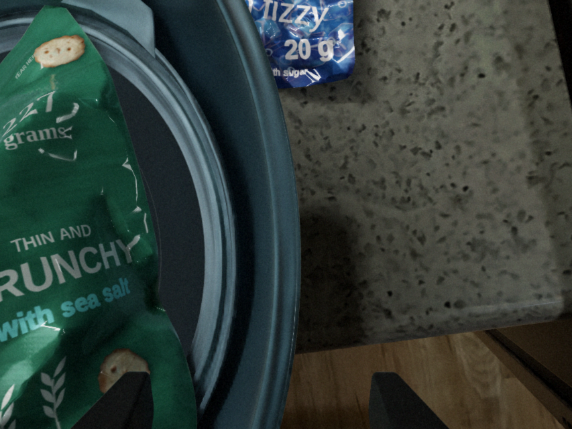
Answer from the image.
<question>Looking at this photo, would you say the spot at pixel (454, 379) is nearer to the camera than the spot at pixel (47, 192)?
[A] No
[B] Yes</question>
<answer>A</answer>
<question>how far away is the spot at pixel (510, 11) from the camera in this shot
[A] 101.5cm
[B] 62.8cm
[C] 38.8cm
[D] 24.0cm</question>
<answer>D</answer>
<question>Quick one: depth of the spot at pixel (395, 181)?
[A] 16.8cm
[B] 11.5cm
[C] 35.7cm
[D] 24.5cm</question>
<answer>D</answer>
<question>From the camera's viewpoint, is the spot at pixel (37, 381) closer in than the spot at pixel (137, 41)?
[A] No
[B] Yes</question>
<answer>B</answer>
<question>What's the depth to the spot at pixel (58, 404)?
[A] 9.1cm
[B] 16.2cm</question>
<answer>B</answer>
